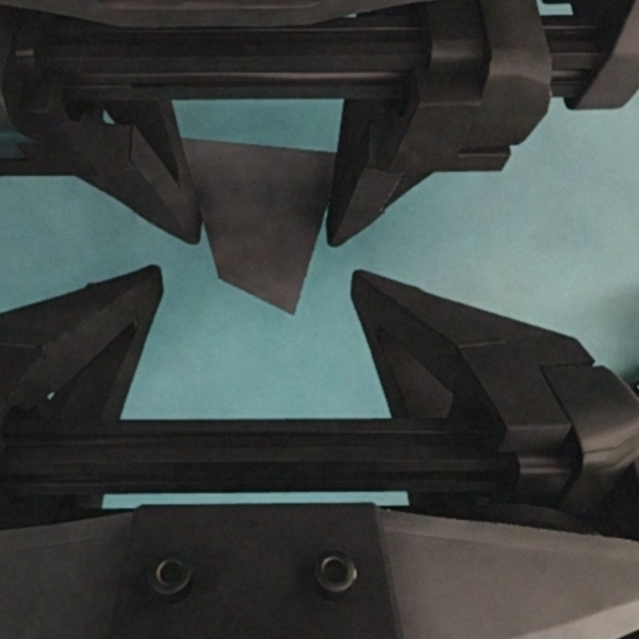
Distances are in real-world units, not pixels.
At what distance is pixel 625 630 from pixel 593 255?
0.228m

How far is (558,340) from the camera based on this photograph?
0.104 metres

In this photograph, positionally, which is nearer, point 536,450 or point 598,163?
point 536,450

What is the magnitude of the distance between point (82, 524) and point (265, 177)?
137 millimetres

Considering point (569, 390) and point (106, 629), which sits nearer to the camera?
point (106, 629)

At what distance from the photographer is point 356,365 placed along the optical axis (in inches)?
9.64

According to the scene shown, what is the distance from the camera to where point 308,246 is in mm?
173

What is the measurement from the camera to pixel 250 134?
9.82 inches

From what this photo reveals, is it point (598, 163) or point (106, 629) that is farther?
point (598, 163)

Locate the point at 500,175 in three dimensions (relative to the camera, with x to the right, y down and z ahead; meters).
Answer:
(0.089, -0.071, 0.261)

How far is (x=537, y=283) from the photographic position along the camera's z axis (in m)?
0.258

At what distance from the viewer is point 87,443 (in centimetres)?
9.0

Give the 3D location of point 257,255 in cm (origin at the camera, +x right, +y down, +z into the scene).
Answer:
(-2.2, -2.2, 17.3)

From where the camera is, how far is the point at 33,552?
0.194ft

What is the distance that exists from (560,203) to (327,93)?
0.662ft

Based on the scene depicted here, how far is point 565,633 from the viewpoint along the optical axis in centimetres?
6.2

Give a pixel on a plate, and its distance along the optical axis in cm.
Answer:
(246,204), 17.5 cm

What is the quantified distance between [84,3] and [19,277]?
7.89 inches
